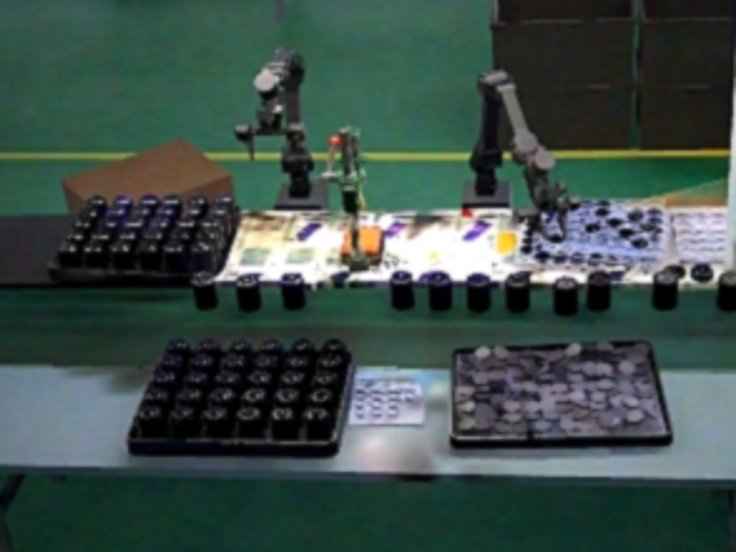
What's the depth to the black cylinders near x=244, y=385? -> 310 centimetres.
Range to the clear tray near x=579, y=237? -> 352 centimetres.
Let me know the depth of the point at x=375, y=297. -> 348 centimetres.
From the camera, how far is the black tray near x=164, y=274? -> 358 centimetres.
